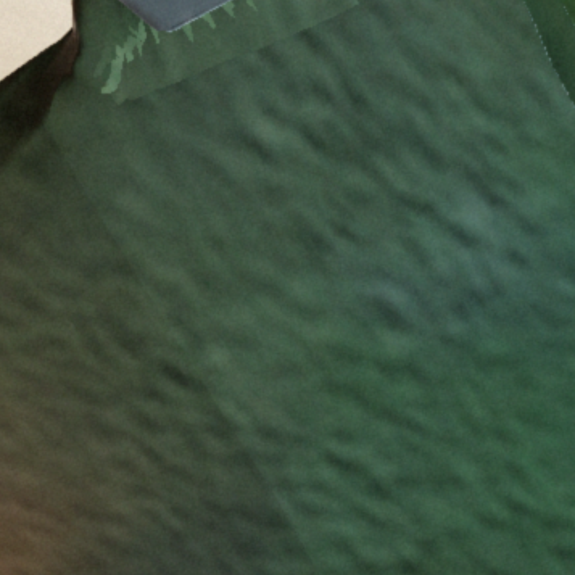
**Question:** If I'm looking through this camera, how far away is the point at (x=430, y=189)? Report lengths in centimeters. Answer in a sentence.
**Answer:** The camera is 51.0 centimetres from the point at (x=430, y=189).

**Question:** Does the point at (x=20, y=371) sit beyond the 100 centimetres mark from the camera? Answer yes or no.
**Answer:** no

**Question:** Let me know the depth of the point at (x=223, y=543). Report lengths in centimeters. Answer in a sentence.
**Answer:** It's roughly 52.6 centimetres from the lens.

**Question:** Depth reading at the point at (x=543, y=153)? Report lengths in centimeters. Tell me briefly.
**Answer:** Looks like 51.0 centimetres.

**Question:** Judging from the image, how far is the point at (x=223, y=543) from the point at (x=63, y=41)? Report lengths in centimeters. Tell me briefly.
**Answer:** approx 7.7 centimetres

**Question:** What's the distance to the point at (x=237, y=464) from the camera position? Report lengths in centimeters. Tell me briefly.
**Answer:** 52.2 centimetres from the camera.

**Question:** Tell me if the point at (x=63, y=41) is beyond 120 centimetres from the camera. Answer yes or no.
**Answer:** no

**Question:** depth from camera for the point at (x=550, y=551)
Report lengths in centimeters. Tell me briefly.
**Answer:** About 52.2 centimetres from the camera.

